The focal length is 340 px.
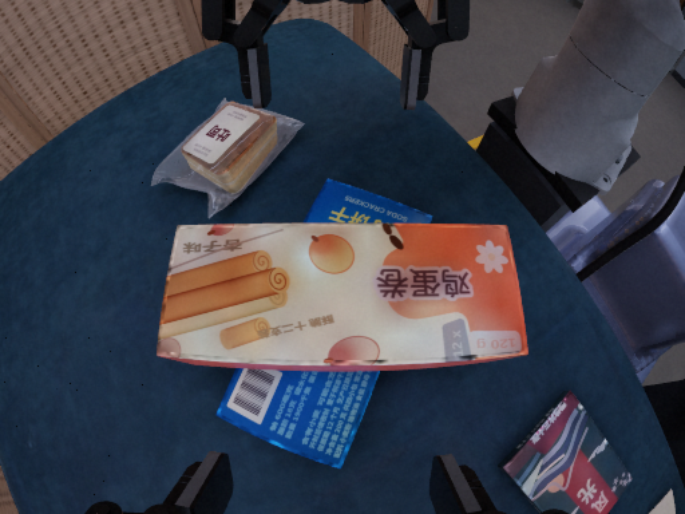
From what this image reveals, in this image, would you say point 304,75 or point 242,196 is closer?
point 242,196

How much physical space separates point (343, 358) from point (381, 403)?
0.111 meters

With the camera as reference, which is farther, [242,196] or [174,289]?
[242,196]

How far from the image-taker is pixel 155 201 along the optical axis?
1.107 ft

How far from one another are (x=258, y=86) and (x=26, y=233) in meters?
0.426

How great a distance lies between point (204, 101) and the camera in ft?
1.308

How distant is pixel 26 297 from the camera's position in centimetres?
29.0

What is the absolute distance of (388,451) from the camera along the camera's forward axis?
0.246m

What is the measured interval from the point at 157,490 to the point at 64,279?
0.832ft

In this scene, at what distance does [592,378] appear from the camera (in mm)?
263

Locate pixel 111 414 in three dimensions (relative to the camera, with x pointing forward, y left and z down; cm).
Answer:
(24.9, 22.2, 15.2)

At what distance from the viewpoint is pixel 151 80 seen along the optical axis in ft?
1.397

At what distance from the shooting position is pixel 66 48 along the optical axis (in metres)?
0.481

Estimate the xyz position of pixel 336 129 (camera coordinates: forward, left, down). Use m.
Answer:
(0.373, 0.007, -0.148)

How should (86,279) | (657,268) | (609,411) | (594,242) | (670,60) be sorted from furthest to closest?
(594,242) → (657,268) → (86,279) → (609,411) → (670,60)

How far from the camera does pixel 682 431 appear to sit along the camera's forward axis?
0.239 metres

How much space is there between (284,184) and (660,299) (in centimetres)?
53.7

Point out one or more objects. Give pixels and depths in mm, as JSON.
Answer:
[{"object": "bread", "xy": [224, 169], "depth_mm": 304}, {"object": "blue cookie box", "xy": [300, 416], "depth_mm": 218}]
